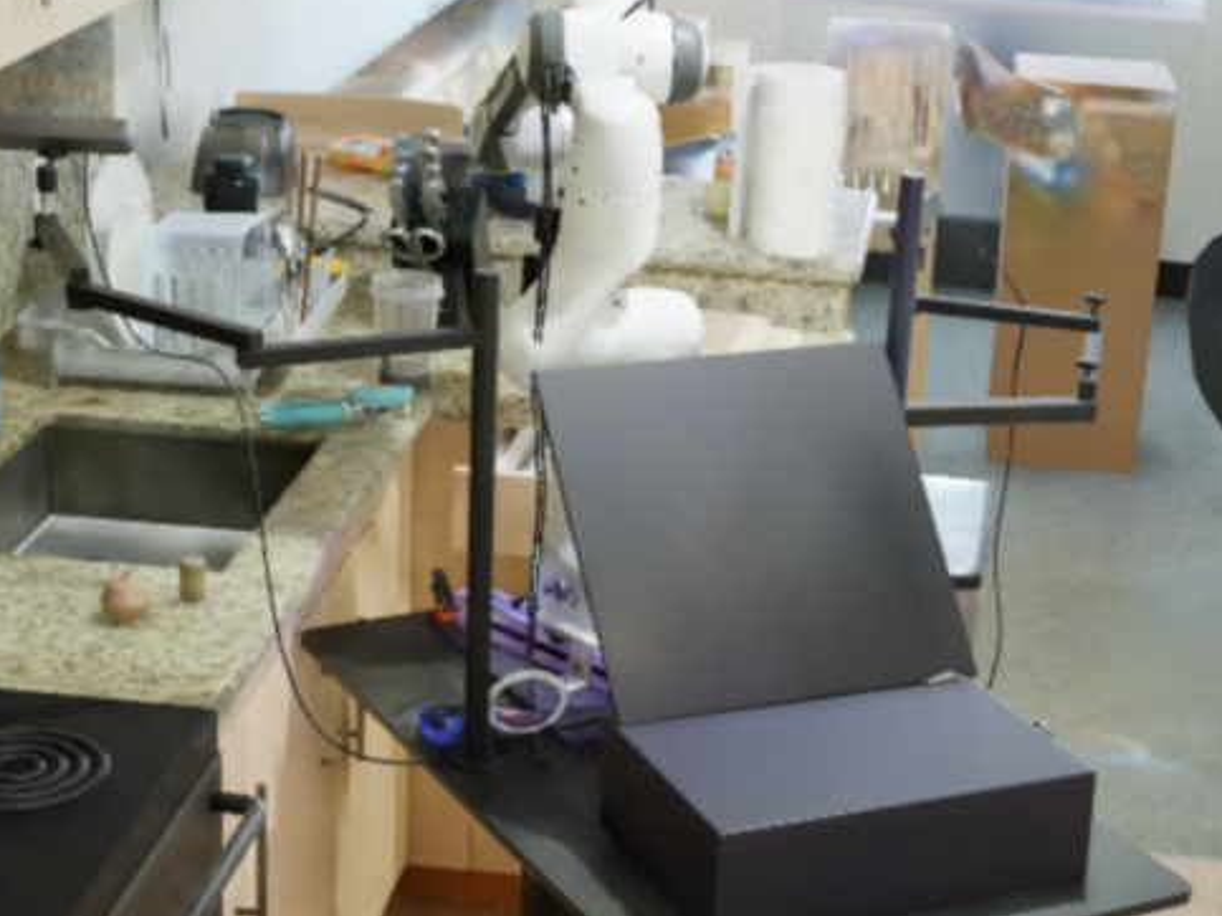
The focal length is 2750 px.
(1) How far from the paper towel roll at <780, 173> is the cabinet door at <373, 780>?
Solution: 111 cm
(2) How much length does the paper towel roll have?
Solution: 30 cm
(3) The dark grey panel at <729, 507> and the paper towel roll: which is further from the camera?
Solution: The paper towel roll
